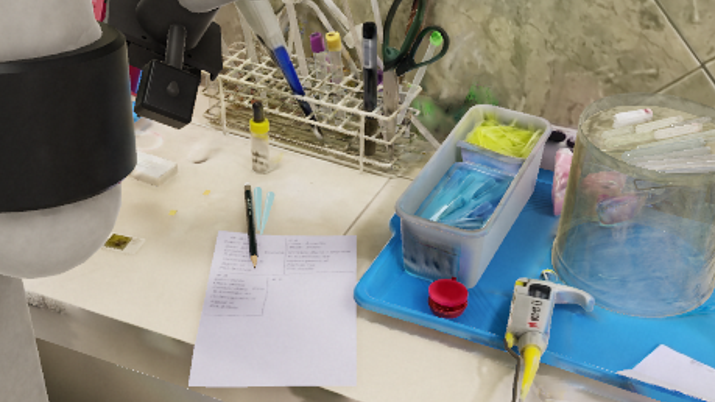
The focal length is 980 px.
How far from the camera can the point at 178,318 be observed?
866 mm

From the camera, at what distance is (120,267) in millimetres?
926

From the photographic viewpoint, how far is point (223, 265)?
926 millimetres

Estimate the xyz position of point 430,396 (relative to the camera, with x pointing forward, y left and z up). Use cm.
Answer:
(79.3, -6.0, -16.0)

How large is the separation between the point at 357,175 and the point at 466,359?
30.8 centimetres

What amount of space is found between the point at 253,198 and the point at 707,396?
494 mm

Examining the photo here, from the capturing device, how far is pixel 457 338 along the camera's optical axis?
2.798ft

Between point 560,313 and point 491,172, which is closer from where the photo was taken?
point 560,313

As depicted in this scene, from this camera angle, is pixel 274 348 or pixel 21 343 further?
pixel 274 348

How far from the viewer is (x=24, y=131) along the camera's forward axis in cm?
39.1

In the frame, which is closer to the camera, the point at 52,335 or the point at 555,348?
the point at 555,348

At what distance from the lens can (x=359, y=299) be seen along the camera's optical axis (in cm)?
86.1

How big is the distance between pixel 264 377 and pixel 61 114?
0.45 metres

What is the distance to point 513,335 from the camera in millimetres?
805

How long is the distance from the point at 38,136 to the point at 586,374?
536 mm

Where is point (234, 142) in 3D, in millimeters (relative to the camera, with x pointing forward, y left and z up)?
(1127, 141, 67)

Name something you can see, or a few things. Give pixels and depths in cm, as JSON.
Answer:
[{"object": "micropipette", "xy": [533, 331], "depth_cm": 79.7}, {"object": "cream test tube rack", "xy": [349, 100], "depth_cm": 111.4}]

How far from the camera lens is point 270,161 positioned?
1.09 metres
